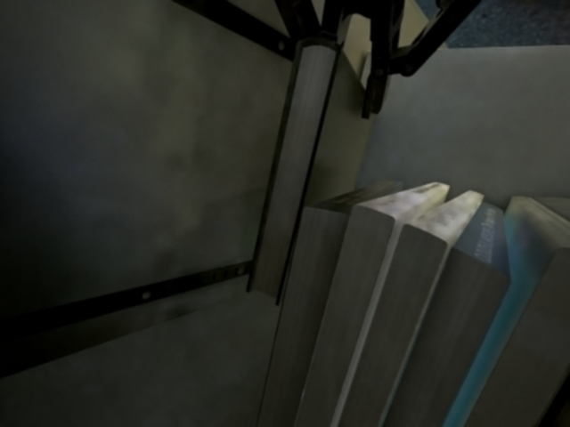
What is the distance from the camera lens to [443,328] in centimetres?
10.1

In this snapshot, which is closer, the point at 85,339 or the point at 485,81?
the point at 85,339

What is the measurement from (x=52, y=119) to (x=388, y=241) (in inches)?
7.55

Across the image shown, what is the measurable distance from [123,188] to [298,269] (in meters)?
0.15

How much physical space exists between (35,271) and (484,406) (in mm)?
240

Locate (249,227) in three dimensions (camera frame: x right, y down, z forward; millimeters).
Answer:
(-38, 15, 309)

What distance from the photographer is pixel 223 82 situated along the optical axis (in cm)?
23.2

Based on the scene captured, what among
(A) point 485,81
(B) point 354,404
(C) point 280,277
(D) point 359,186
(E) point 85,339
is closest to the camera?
(B) point 354,404

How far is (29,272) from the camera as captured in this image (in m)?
0.18

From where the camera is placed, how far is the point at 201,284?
285 millimetres

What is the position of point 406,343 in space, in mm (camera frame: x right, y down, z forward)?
(40, 43, 95)

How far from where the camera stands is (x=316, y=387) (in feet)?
0.38

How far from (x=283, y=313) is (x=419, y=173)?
0.25 meters

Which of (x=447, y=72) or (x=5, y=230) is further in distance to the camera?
(x=447, y=72)

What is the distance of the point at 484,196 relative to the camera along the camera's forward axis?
0.28 meters

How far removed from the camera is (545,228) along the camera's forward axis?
10.0 centimetres

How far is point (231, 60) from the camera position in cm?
23.1
